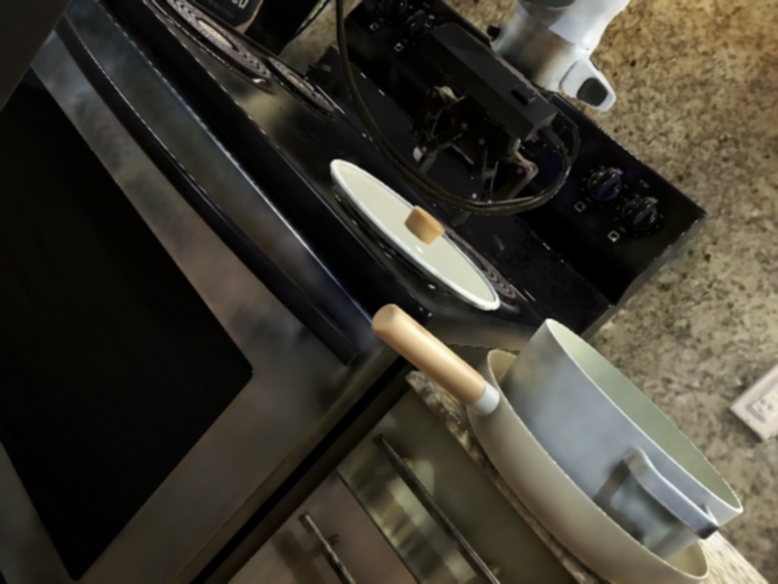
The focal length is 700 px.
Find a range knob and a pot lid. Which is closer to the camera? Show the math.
Range knob: at (418, 22), depth ~ 128.6 cm
Pot lid: at (415, 245), depth ~ 73.7 cm
Compare the depths: 73.7 < 128.6
Closer: pot lid
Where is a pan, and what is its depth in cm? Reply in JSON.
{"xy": [562, 507], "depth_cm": 57.2}
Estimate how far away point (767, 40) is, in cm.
112.9
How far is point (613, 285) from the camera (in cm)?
109.9
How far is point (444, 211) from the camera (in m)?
1.231
